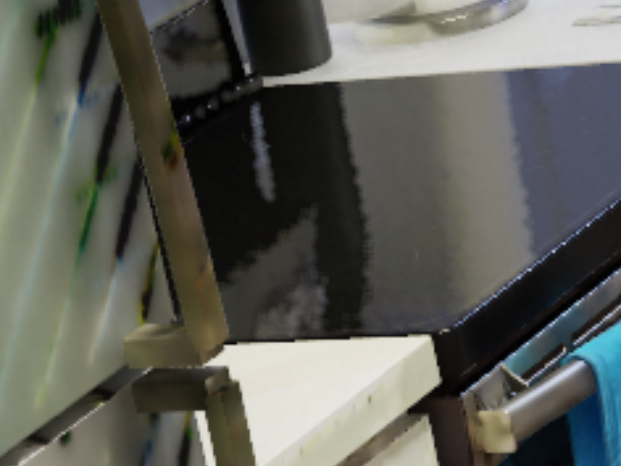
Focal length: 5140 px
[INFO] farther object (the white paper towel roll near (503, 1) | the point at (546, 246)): The white paper towel roll near (503, 1)
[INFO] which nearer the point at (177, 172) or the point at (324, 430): The point at (177, 172)
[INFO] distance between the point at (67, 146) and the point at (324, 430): 66cm
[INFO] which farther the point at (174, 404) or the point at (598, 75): The point at (598, 75)
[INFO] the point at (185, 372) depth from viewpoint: 323cm
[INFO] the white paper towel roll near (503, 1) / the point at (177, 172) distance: 175cm
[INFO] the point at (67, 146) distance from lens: 318cm
